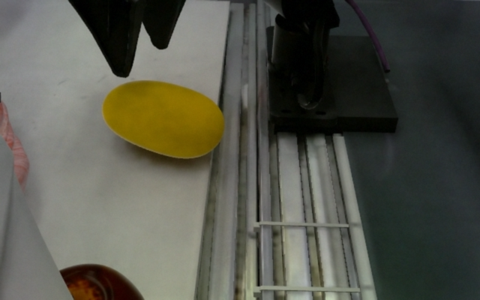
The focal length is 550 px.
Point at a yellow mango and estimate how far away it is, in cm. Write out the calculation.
Position in the image: (145, 105)
Opposite edges: (105, 98), (221, 136)
Apparent size = sqrt((221 - 105)^2 + (136 - 98)^2) = 122 px
True size: about 11.9 cm
Distance from the camera = focal length * true size / apparent size = 550 * 11.9 / 122 = 53.6 cm
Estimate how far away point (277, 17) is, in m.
0.613
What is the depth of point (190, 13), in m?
0.807
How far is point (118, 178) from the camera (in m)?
0.529
